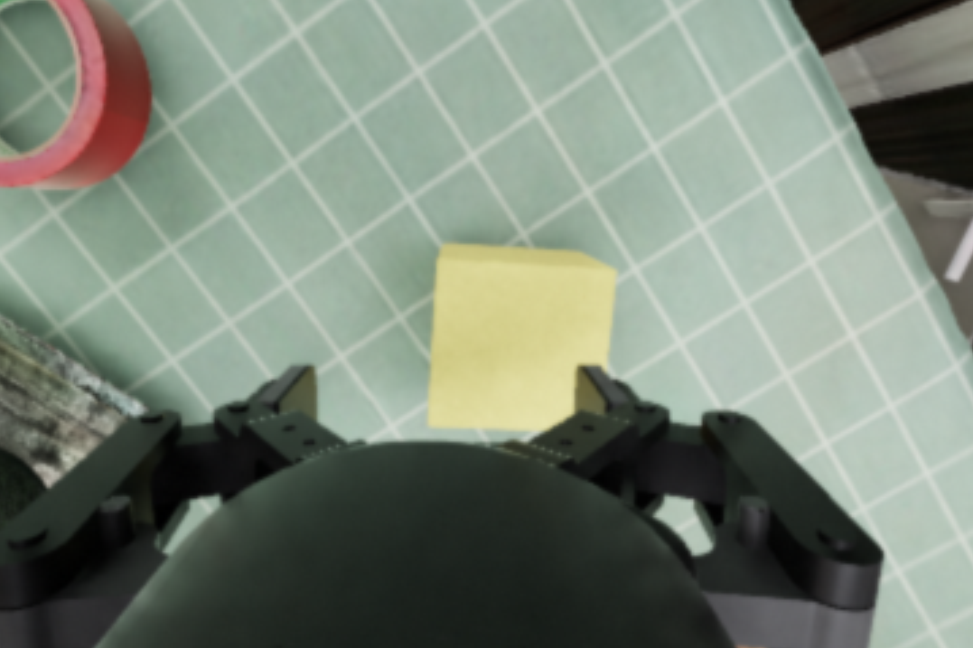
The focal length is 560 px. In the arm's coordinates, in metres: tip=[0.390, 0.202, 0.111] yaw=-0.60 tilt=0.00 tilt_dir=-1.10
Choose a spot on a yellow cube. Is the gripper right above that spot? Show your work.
Yellow cube: pixel (483, 364)
Going straight down, the gripper lands at: (448, 355)
Gap right in the image ≈ 0.014 m
Gap up in the image ≈ -0.003 m
Image right, in the arm's axes = (cos(yaw), sin(yaw)) = (cos(-0.60), sin(-0.60)) = (0.825, -0.565)
Image up, in the arm's axes = (-sin(yaw), cos(yaw)) = (0.565, 0.825)
Move = gap right × image right + gap up × image up = 0.014 × (0.825, -0.565) + (-0.003) × (0.565, 0.825) = (0.010, -0.010) m
New position = tip + move = (0.390, 0.202) + (0.010, -0.010) = (0.400, 0.192) m
Length of the move = √(0.010² + (-0.010)²) = 0.014 m
Lined up (within 0.02 m)? 0.014 < 0.02, so yes
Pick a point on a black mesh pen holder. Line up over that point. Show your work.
Black mesh pen holder: pixel (17, 492)
Going straight down, the gripper lands at: (448, 355)
Gap right in the image ≈ -0.239 m
Gap up in the image ≈ -0.097 m
Image right, in the arm's axes = (cos(yaw), sin(yaw)) = (cos(-0.60), sin(-0.60)) = (0.825, -0.565)
Image up, in the arm's axes = (-sin(yaw), cos(yaw)) = (0.565, 0.825)
Move = gap right × image right + gap up × image up = -0.239 × (0.825, -0.565) + (-0.097) × (0.565, 0.825) = (-0.252, 0.055) m
New position = tip + move = (0.390, 0.202) + (-0.252, 0.055) = (0.138, 0.257) m
Length of the move = √((-0.252)² + 0.055²) = 0.258 m
Already lined up (within 0.02 m)? 0.258 ≥ 0.02, so no
